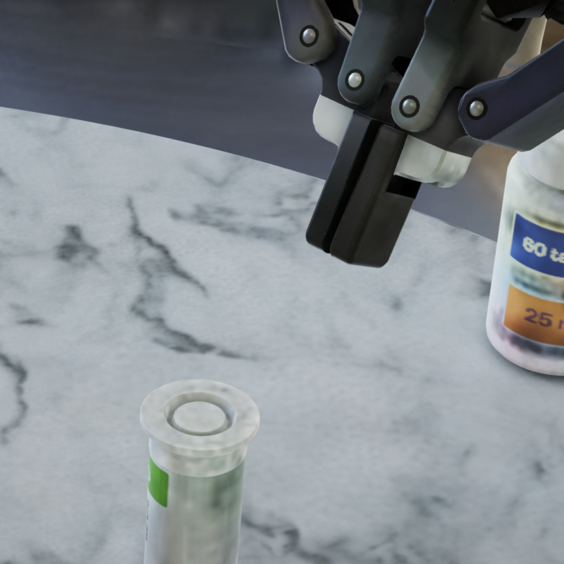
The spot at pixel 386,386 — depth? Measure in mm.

805

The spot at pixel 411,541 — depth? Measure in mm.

732

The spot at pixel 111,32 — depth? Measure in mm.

1627

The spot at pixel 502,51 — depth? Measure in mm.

572

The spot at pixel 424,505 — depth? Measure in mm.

749

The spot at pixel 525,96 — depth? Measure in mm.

545

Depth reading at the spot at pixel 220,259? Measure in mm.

870

